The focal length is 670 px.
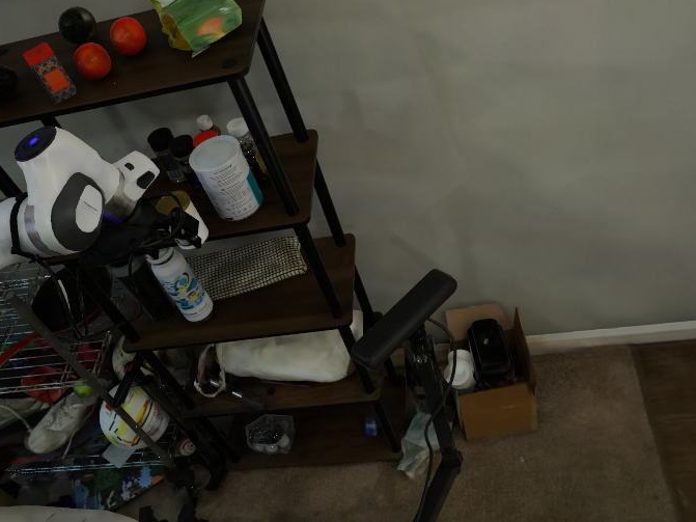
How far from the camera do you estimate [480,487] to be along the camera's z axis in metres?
1.988

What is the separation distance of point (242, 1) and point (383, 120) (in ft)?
1.609

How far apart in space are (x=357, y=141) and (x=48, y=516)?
41.83 inches

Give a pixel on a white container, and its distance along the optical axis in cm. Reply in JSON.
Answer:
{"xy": [237, 201], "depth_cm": 133.7}

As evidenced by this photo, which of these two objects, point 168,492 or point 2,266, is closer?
point 2,266

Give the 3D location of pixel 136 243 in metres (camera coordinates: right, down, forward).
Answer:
(-0.324, -0.027, 1.028)

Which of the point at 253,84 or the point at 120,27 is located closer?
the point at 120,27

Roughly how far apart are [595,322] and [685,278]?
11.63 inches

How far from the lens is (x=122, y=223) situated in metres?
1.059

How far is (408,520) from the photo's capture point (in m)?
1.971

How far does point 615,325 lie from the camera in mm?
2128

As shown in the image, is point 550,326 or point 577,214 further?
point 550,326

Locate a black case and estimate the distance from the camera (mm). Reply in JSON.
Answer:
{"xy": [495, 362], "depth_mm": 1930}

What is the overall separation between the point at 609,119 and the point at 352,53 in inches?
24.44

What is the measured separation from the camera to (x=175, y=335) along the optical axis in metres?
1.686

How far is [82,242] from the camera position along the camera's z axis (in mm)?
945

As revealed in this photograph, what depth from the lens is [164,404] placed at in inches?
77.67

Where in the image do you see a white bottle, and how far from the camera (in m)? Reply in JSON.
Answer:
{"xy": [184, 283], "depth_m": 1.585}

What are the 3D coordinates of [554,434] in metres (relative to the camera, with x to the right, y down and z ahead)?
(0.622, 0.522, 2.047)

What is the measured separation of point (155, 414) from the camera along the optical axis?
2.012m
